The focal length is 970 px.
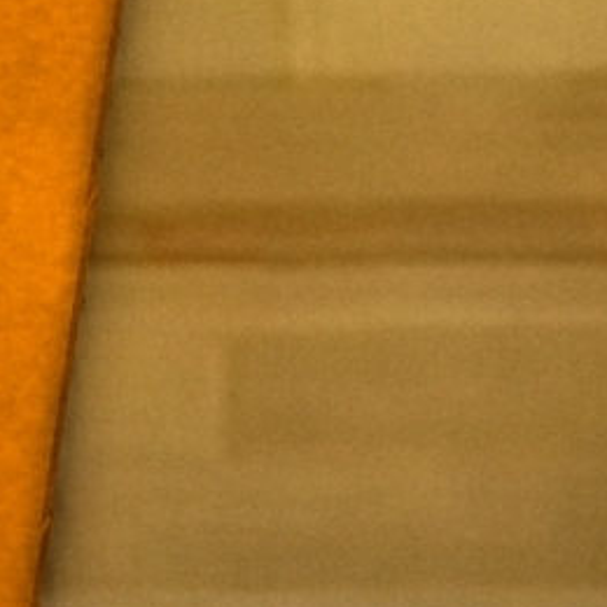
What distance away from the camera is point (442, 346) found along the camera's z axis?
0.682 feet

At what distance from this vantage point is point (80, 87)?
206mm

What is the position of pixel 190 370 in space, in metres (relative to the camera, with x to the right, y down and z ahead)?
(-0.024, 0.014, 0.209)

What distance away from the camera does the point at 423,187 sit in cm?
20.9

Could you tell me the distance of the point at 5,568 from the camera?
20.4cm

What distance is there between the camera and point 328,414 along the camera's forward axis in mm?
208

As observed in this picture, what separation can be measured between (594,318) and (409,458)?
5.0cm

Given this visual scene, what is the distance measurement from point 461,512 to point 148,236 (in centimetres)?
9.0

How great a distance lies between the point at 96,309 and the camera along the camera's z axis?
0.21m

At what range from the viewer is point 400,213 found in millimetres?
209

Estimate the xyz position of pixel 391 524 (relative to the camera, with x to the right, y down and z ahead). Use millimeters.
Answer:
(19, 48, 207)

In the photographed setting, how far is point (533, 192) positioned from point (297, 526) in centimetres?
8.8

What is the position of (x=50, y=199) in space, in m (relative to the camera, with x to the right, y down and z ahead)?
(-0.053, -0.022, 0.206)

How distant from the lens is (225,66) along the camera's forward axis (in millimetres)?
211

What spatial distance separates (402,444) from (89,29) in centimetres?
11.1

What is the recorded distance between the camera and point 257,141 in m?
0.21

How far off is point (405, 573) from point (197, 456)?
5.1 centimetres
